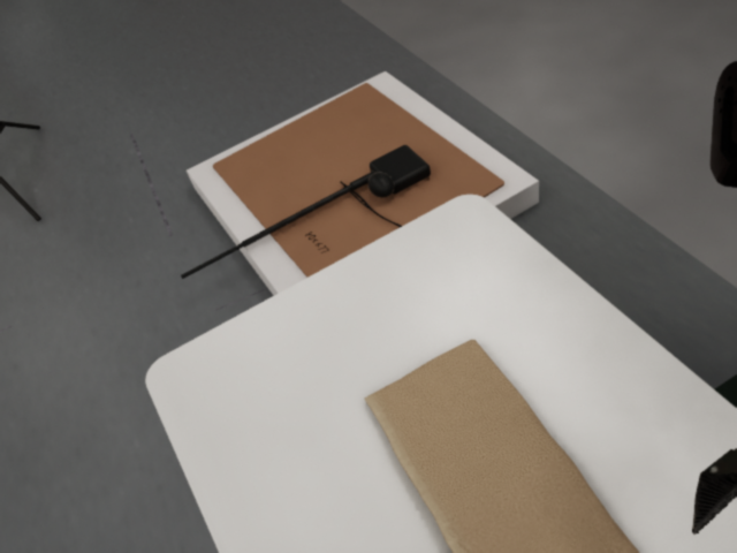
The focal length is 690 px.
Q: checking depth order, the point at column 704, row 365 or the white box at column 230, row 207 nearer the camera?
A: the point at column 704, row 365
Q: Compute the norm of the vector from the white box at column 230, row 207 to the long brown strip at column 481, row 464. Report lengths in metres. Roughly is fine.
A: ~1.7 meters
Q: Range to the long brown strip at column 481, row 464? Report lengths in metres. Roughly is fine.
A: ~0.8 meters
